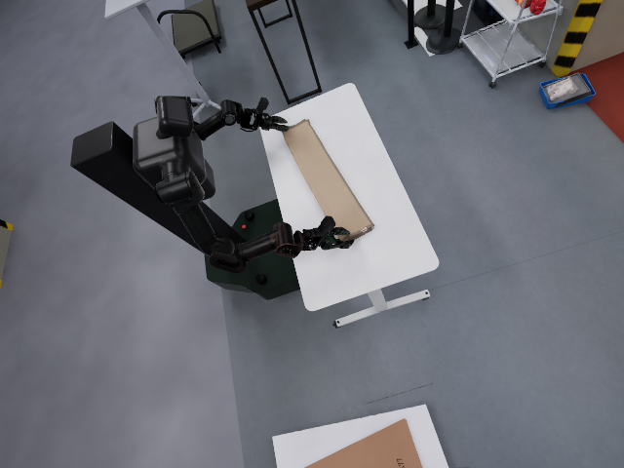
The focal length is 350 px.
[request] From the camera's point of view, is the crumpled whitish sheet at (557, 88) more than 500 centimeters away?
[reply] no
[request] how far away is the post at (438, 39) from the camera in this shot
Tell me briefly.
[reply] The depth is 299 centimeters.
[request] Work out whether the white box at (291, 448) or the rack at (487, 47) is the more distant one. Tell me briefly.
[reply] The rack lies farther out.
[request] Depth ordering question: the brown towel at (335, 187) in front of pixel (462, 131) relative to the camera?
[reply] yes
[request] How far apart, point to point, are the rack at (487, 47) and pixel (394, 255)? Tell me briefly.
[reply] Roughly 228 centimeters in a straight line.
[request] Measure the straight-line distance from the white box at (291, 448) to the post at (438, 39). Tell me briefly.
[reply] It comes to 330 centimeters.
